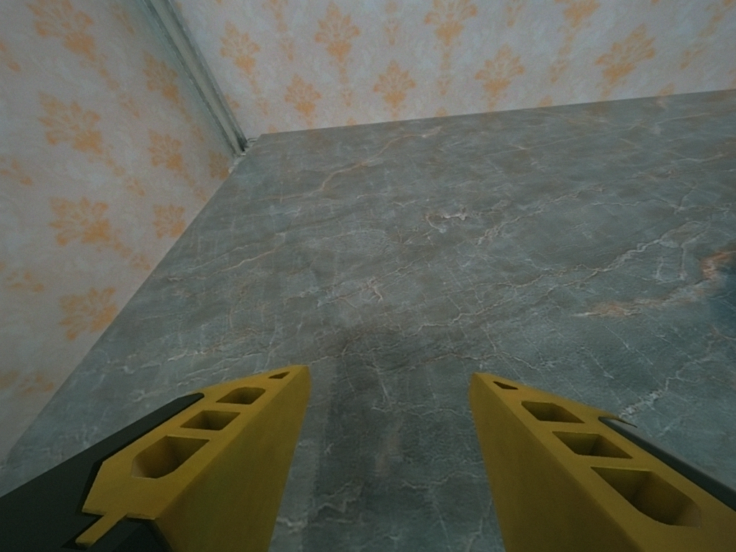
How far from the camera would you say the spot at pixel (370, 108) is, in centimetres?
37.2 cm

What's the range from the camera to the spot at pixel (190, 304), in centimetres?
20.3 cm

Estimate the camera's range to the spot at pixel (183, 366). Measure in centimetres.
17.0 cm

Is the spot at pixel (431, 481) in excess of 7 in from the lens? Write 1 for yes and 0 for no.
0

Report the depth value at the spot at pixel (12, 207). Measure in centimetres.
20.2 cm

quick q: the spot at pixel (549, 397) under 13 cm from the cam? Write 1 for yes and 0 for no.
1

